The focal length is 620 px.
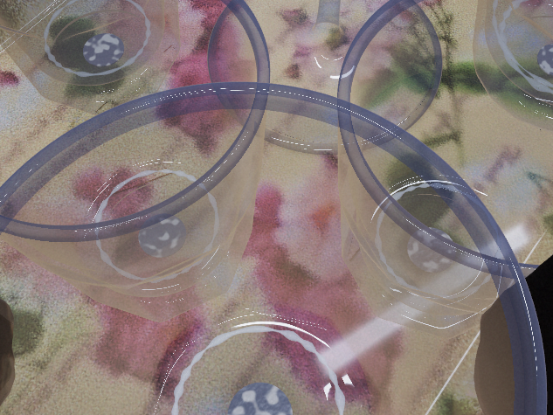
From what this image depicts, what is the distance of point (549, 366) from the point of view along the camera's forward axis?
0.061 metres

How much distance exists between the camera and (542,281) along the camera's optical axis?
0.062 metres

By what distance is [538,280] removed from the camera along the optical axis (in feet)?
0.205

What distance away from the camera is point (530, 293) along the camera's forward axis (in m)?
0.064

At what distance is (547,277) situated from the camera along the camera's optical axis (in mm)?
61

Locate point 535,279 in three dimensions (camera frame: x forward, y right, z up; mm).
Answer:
(63, 26, -7)

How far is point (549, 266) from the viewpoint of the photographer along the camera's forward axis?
6.0cm

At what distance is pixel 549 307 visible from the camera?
60 millimetres

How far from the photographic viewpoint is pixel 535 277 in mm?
63

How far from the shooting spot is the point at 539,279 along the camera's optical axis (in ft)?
0.205

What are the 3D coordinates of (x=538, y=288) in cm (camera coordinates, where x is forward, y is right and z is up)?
(6.3, 2.6, -0.8)

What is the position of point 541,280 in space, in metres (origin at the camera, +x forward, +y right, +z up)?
(0.062, 0.026, -0.007)
